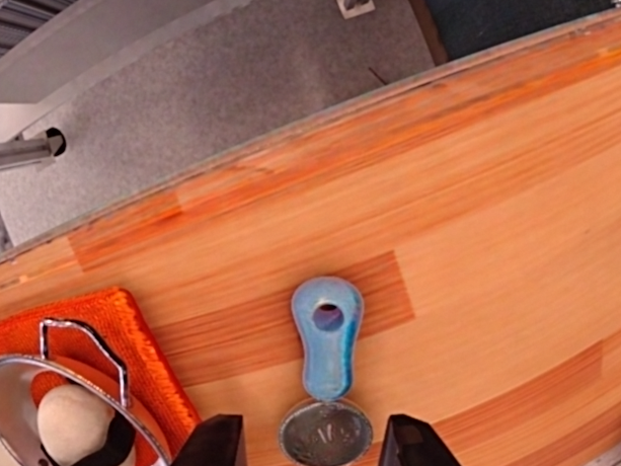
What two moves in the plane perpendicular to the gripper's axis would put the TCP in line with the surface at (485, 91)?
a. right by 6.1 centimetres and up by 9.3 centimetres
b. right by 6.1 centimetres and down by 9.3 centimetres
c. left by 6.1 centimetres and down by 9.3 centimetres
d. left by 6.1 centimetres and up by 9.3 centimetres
a. right by 6.1 centimetres and up by 9.3 centimetres
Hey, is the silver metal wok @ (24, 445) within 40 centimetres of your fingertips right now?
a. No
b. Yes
b. Yes
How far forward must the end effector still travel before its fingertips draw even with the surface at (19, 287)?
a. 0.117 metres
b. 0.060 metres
b. 0.060 metres
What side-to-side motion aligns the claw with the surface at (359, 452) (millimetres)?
Right by 19 millimetres
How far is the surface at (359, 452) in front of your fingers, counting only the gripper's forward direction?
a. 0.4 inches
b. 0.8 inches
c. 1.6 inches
c. 1.6 inches
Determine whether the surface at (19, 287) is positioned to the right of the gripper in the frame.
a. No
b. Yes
a. No
